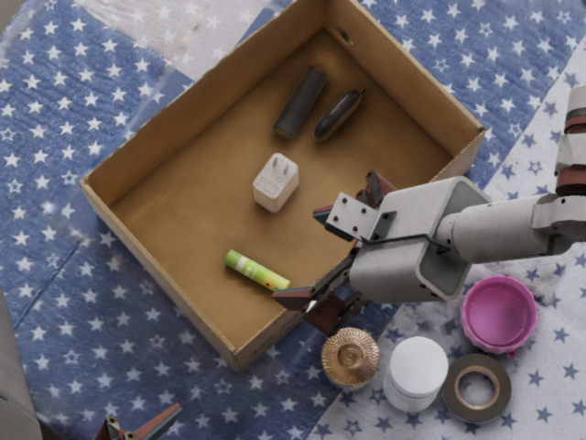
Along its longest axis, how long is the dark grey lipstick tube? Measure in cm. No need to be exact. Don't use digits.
Seven centimetres
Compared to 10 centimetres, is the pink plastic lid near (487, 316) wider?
No
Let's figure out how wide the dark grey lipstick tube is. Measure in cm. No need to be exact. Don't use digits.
Two centimetres
